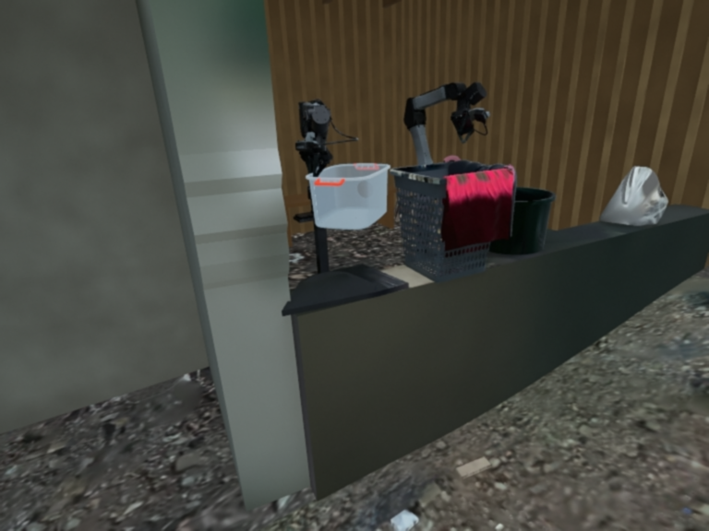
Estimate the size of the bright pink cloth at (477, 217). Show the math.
Real size ≈ 24.8 cm
Edge pixels: (477, 172), (477, 243)
Apparent size = 243 - 172 = 71 px
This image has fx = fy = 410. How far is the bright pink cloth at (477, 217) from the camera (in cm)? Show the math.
Depth = focal length × real size / apparent size = 410 × 24.8 / 71 = 143.2 cm
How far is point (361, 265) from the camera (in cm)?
166.1
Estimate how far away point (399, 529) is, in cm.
143.9
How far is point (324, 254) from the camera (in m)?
1.83
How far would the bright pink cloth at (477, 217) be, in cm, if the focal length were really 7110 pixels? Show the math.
Depth = focal length × real size / apparent size = 7110 × 24.8 / 71 = 2483.5 cm
